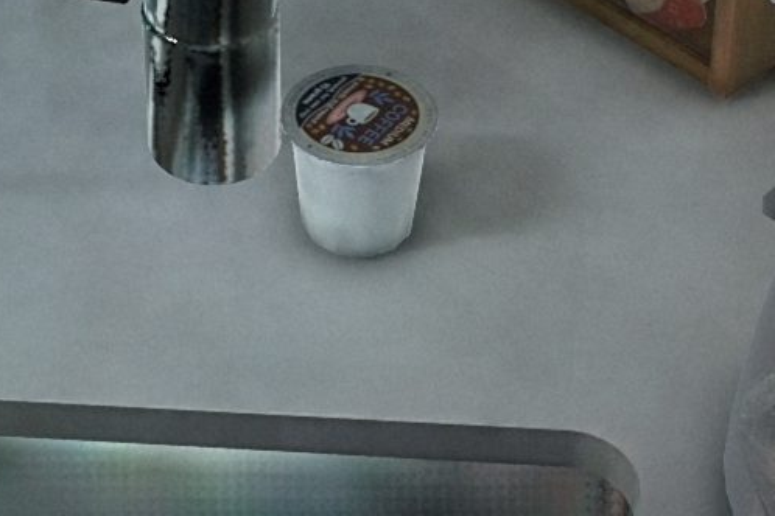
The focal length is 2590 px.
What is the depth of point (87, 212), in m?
0.859
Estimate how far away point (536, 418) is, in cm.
78.3
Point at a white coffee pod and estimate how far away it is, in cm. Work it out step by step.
Position in the image: (335, 140)
Edges: (349, 65), (387, 250)
Span in the image = √((387 − 349)² + (250 − 65)²) = 189 px
Physical span ≈ 6.1 cm
Distance = focal length × physical span / span in the image = 2590 × 6.1 / 189 = 83.6 cm
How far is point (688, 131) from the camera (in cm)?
88.9
